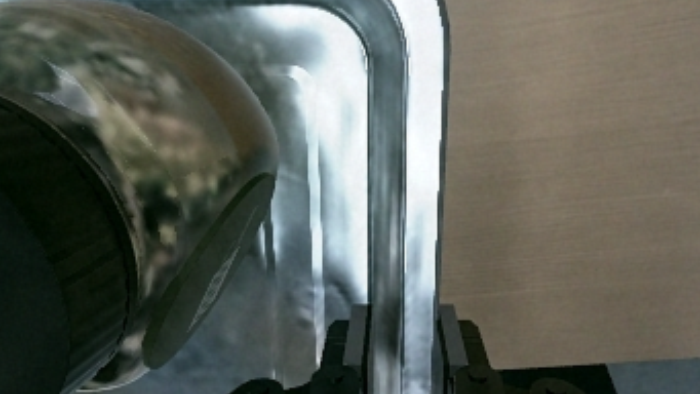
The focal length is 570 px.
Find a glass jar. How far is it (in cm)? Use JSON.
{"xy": [74, 76], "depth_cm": 10.3}
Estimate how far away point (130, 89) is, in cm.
10.6
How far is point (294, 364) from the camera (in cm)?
20.1
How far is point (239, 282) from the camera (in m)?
0.192
